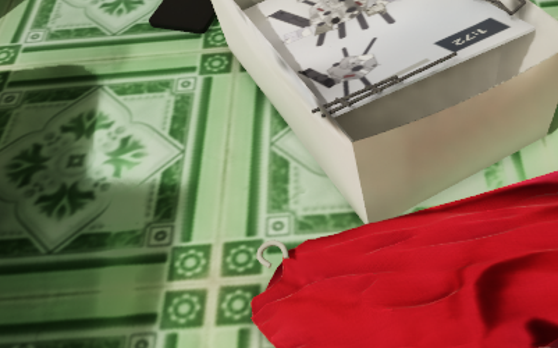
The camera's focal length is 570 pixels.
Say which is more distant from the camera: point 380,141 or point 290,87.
point 290,87

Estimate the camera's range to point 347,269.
43.2 cm

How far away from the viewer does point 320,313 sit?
41.5 cm

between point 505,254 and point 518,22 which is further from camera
point 518,22

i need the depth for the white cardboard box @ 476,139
47.3 cm

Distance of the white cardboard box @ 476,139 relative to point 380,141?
10.4 cm

